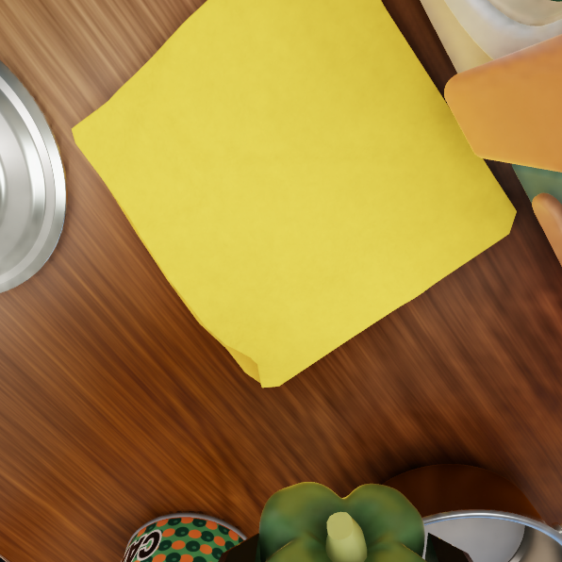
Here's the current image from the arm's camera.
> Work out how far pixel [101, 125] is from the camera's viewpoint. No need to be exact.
0.15 meters
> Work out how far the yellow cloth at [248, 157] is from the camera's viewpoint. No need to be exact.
0.14 meters
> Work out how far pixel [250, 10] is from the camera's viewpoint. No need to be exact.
0.13 meters
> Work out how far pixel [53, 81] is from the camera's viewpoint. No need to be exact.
0.15 meters
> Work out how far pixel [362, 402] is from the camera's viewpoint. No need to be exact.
0.18 meters
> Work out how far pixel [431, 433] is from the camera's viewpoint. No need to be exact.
0.18 meters
